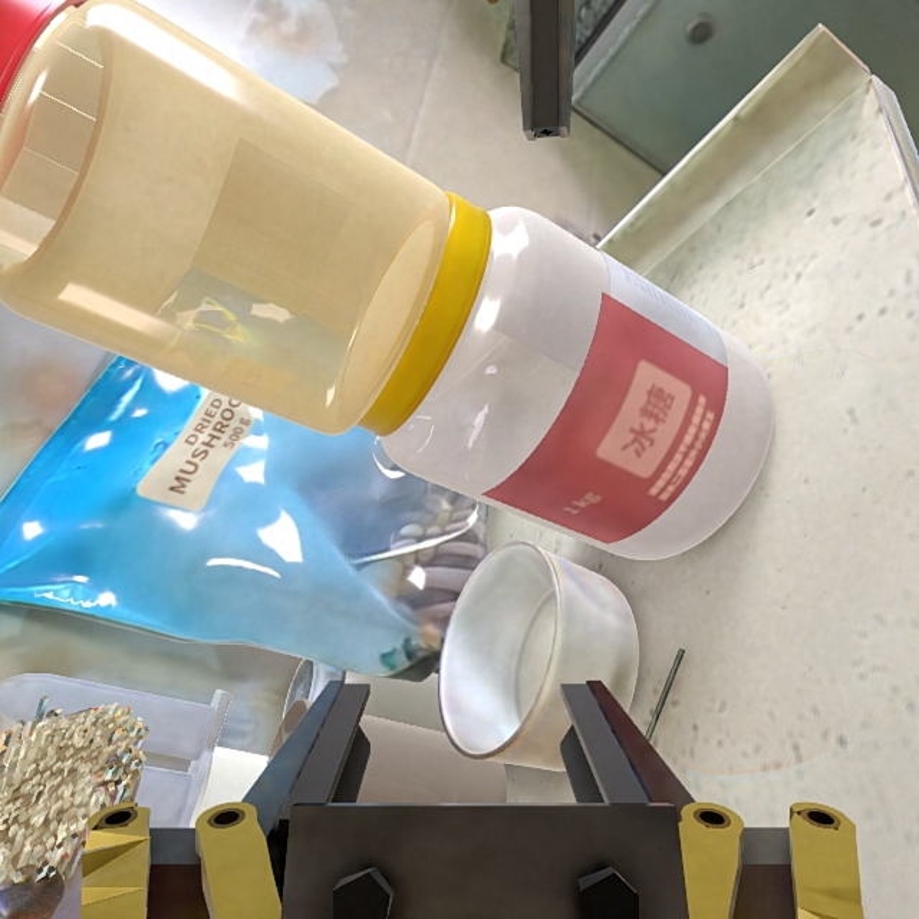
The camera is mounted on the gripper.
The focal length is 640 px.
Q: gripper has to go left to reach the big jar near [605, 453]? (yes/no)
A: No.
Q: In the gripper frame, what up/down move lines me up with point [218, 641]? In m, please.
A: Down 0.049m.
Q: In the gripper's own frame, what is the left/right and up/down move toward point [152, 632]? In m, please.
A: Left 0.200m; down 0.043m.
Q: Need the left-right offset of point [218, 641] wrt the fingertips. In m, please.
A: Left 0.158m.
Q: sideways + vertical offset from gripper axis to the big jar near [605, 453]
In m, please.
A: Right 0.062m; up 0.075m.
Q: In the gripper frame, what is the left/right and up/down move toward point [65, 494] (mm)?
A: Left 275mm; up 44mm.
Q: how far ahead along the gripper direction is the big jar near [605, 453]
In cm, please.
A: About 9.3cm.
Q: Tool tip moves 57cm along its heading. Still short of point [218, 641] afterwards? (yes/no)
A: No.
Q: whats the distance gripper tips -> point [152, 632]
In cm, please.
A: About 30.6cm.
